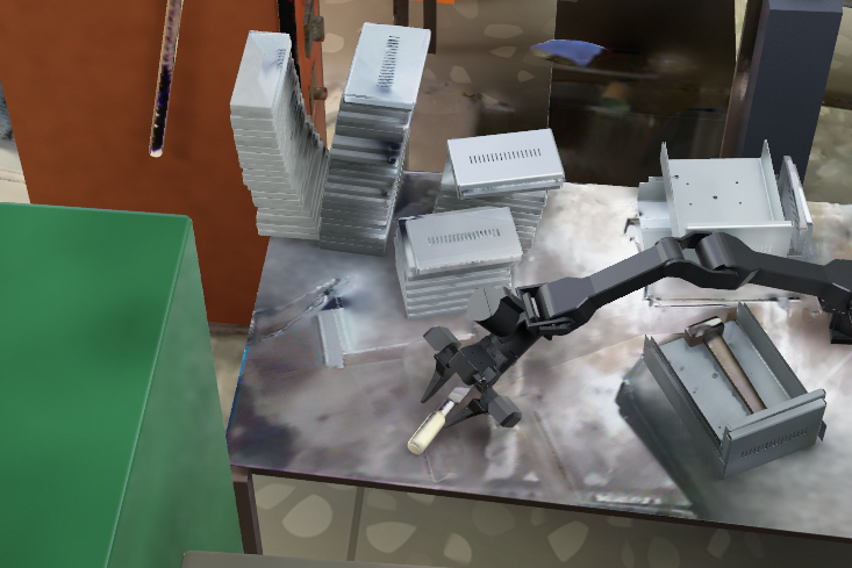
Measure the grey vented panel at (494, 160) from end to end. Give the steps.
Physical span: about 17.4 cm
Edge pixels: (451, 165), (557, 153)
Span in pixels = sqrt((557 - 451)^2 + (165 - 153)^2) = 107 px
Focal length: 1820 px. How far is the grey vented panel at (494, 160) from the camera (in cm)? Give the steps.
Distance from the camera = focal length * physical span / span in pixels = 1820 * 17.4 / 107 = 296.0 cm
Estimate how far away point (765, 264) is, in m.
2.740
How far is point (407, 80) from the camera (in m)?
2.762
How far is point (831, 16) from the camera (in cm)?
345.2
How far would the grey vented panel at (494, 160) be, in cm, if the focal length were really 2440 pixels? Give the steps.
Distance from the camera = focal length * physical span / span in pixels = 2440 * 17.4 / 107 = 396.8 cm
